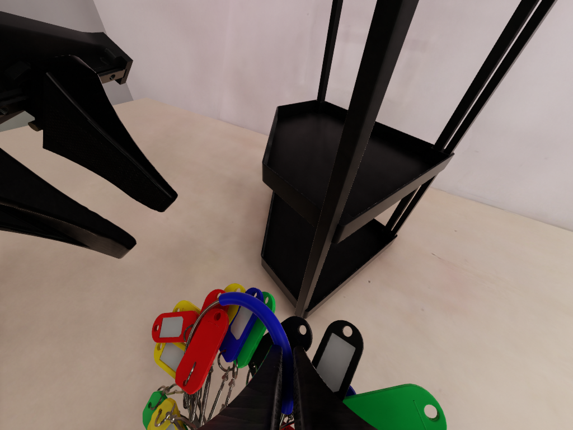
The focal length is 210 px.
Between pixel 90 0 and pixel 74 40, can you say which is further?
pixel 90 0

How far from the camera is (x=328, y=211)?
0.133 metres

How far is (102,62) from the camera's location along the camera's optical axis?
126 millimetres

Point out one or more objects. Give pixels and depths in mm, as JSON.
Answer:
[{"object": "black rack", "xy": [352, 177], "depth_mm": 116}]

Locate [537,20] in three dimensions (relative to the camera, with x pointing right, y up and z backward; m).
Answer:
(0.195, 0.151, -0.161)

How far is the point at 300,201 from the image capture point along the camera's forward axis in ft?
0.560

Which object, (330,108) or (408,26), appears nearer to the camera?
(408,26)

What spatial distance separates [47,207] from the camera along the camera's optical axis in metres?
0.077

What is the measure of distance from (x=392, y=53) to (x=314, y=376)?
128 millimetres

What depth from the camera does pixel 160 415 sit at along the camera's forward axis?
135 millimetres

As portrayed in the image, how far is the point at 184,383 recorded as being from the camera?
129mm

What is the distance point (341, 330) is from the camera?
0.118m

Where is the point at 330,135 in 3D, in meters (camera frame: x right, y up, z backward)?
(0.064, 0.116, -0.300)

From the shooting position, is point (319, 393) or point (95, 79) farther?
point (95, 79)

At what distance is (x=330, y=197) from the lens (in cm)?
12.7

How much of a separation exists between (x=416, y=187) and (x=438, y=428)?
0.623 feet

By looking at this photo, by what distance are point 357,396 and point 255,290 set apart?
0.081 meters

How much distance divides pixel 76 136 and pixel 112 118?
20 mm
